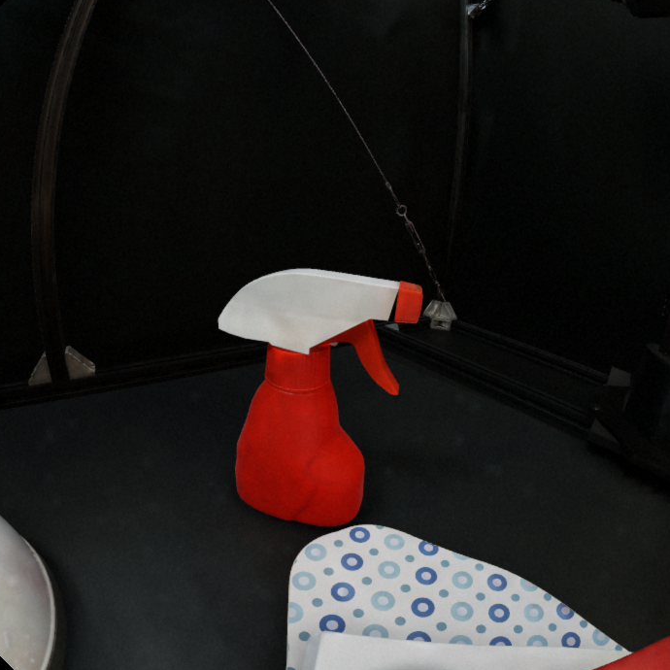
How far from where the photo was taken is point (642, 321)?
1.168 ft

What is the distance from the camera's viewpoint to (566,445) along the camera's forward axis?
24.8 cm

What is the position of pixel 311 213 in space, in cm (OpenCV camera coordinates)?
(-3.0, -15.2, 38.9)

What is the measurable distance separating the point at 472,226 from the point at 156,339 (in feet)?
1.735

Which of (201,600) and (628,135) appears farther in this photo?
(628,135)

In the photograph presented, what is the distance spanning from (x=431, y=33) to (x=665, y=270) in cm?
56.3

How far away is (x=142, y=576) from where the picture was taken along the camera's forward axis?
115 mm

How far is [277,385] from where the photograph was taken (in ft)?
0.487

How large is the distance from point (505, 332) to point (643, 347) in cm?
26.2

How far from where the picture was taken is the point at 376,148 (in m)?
0.414

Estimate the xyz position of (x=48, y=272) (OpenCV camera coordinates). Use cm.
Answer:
(-25.4, -5.4, 20.7)

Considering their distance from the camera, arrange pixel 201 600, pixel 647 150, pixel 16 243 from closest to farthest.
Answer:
pixel 201 600
pixel 16 243
pixel 647 150

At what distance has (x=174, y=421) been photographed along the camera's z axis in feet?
0.820

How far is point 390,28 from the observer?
1.138 ft

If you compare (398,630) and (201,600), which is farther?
(201,600)

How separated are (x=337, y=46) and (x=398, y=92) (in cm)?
12.8

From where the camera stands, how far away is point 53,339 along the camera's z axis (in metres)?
0.230
